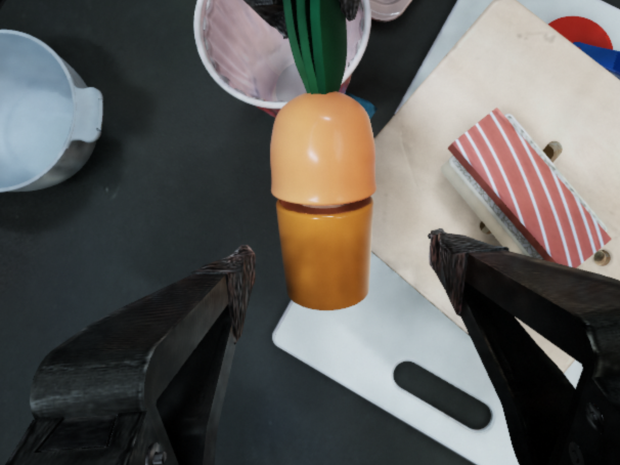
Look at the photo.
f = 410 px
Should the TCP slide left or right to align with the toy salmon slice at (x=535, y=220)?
Right
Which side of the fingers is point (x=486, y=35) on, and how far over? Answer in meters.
0.084 meters to the right
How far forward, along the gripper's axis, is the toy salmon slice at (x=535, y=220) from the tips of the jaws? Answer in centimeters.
2.4 centimeters
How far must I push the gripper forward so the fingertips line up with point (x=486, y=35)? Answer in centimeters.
10.9 centimeters
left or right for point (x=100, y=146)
Left
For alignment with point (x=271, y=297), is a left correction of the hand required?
Yes
